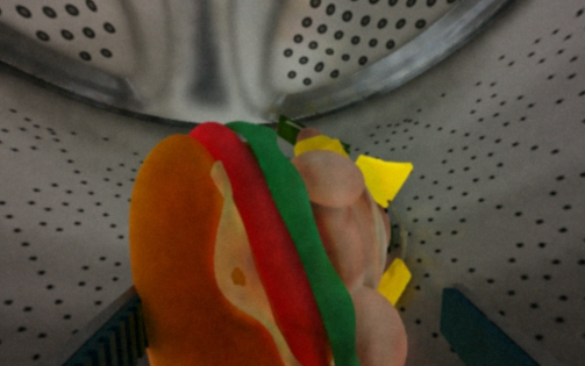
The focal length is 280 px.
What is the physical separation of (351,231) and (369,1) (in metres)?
0.190

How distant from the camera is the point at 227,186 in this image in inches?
3.19

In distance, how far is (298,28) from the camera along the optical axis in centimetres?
22.8

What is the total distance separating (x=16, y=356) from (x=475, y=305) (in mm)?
209

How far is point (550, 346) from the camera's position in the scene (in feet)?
0.442

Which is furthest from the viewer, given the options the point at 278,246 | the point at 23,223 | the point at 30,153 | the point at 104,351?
the point at 30,153

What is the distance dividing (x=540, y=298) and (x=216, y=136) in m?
0.178

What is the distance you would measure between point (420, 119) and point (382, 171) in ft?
0.386

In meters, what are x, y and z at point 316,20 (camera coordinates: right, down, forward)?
(0.019, -0.130, 0.224)

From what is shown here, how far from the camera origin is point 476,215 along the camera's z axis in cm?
17.9

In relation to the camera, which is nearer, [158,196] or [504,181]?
[158,196]

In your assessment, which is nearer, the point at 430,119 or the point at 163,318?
the point at 163,318

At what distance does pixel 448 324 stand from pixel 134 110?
27.6 centimetres

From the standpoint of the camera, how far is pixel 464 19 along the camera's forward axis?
9.00 inches

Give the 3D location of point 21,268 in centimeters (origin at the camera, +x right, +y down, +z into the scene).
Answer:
(-15.7, 5.0, 16.3)

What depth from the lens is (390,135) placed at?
0.243 m

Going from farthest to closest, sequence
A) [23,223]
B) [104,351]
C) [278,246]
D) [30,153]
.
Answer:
[30,153] > [23,223] > [278,246] > [104,351]

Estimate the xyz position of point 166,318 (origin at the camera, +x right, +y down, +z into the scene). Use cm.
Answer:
(-3.2, 3.5, 7.3)

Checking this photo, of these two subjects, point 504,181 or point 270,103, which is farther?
point 270,103

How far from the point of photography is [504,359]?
0.063 meters

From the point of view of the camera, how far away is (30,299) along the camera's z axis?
6.23 inches

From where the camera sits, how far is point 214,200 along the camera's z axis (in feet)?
0.265

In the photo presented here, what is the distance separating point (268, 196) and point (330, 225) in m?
0.038
